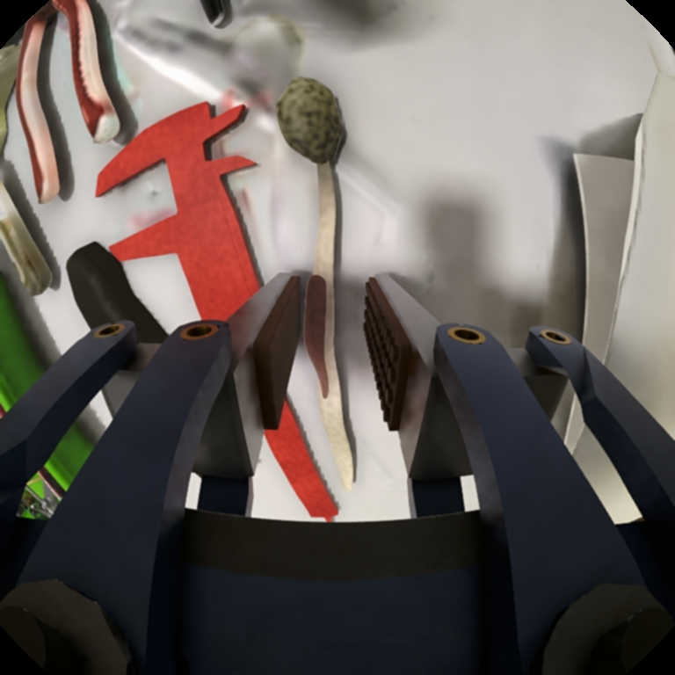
Operator: how far forward must the claw go to be level with the red caliper at column 210, row 249
Report lengths in inches. Reply in plain English.
Robot: 0.3in ahead.
Operator: Forward gap along the approach axis between gripper tips and the surface at column 418, row 168? Report lengths in inches. Reply in plain English.
Robot: Around 0.5in to go.
Operator: Should the TCP slide left or right to align with the red caliper at column 210, row 249? Reply in plain English.
Robot: From what I can see, left.
Operator: How far is the red caliper at column 210, row 249 displaced vertically from the end effector's aim, in the end effector frame? Report lengths in inches. Reply in plain English.
Robot: Shift 0.8in up to line up.
Operator: The surface at column 418, row 168, relative to the gripper: left side or right side? Reply in plain English.
Robot: Right!
